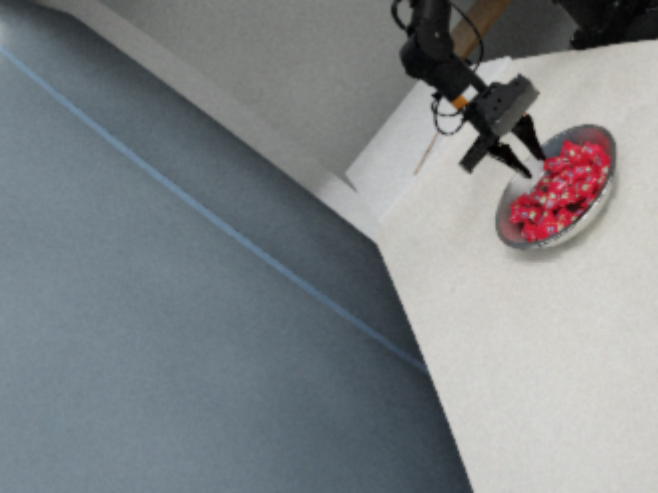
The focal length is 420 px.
Question: For this image, determine the depth of the steel bowl @ x=554, y=149. Roughly is fine. Reply in plain English.
Answer: It's 62 cm away.

Question: Work out how far pixel x=165, y=241 is from the camera's viewpoint. Roughly is fine. Reply in plain English.
Answer: 98 cm, roughly.

Question: the depth at pixel x=374, y=375? Roughly is fine. Reply in plain English.
Answer: The depth is 119 cm.

Question: What's the z-distance of pixel x=197, y=269 from the camera? Roughly is fine. Reply in plain English.
Answer: 99 cm from the camera.

Question: Distance, pixel x=3, y=53 to the steel bowl @ x=554, y=149? Roughly is fine. Reply in plain English.
Answer: Around 168 cm, point to point.

Question: what is distance between pixel x=287, y=339 and pixel x=197, y=269
Roughly is fine. Reply in plain English.
Answer: Somewhere around 28 cm.

Question: From where this photo was taken, how far away is pixel x=287, y=339? Roughly is fine. Reply in plain English.
Answer: Maybe 103 cm.

